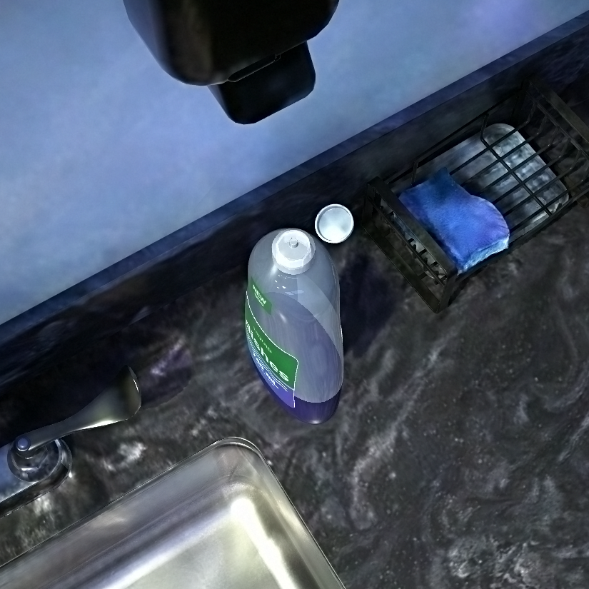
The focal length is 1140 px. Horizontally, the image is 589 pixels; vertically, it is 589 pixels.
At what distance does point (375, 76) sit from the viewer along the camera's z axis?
93.3cm

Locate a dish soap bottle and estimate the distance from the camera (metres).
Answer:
[278,334], 0.828 metres

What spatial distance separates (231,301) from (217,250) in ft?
0.203

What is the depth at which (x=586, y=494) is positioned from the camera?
3.148 feet

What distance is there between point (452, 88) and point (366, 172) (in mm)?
106

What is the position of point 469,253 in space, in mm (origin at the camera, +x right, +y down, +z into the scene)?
(149, -35, 966)

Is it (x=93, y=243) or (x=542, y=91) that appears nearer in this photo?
(x=93, y=243)

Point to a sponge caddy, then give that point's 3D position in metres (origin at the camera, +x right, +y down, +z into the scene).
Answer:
(373, 230), at (0.073, -0.059, 1.057)

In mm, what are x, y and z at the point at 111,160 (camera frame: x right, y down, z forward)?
(-131, -96, 818)

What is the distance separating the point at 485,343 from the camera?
1.015 metres

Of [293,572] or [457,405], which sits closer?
[457,405]

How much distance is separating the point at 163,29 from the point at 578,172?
616 mm

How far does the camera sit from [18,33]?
65.4 cm

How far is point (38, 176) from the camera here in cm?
78.4

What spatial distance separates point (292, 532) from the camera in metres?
1.032

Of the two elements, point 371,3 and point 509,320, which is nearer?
point 371,3

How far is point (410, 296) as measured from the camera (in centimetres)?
103.3

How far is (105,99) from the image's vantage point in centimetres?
75.3

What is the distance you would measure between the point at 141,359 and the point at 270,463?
0.150 meters
